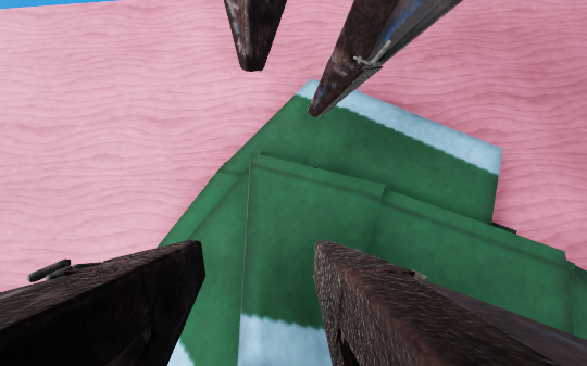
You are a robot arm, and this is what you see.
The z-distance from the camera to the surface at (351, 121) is 13 centimetres.
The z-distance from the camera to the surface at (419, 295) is 4 centimetres.
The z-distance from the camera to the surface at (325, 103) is 9 centimetres.
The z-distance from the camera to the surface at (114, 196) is 13 centimetres.
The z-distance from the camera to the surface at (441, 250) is 9 centimetres.
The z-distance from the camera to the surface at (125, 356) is 5 centimetres.
